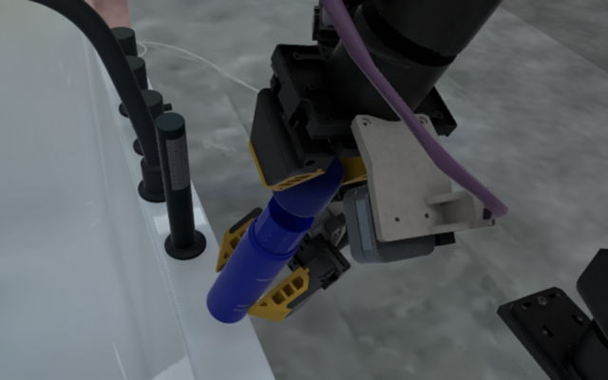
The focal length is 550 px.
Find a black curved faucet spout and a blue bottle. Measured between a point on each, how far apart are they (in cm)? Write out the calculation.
Black curved faucet spout: at (118, 66), depth ≈ 58.1 cm
Blue bottle: at (229, 292), depth ≈ 49.7 cm
Difference across the image ≈ 25.5 cm
Depth difference = 58.1 - 49.7 = 8.4 cm
Straight-line distance = √(difference across the image² + depth difference²) = √(25.5² + 8.4²) = 26.8 cm
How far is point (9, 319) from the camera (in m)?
1.112
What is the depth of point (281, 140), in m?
0.322
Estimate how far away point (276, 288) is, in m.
0.513
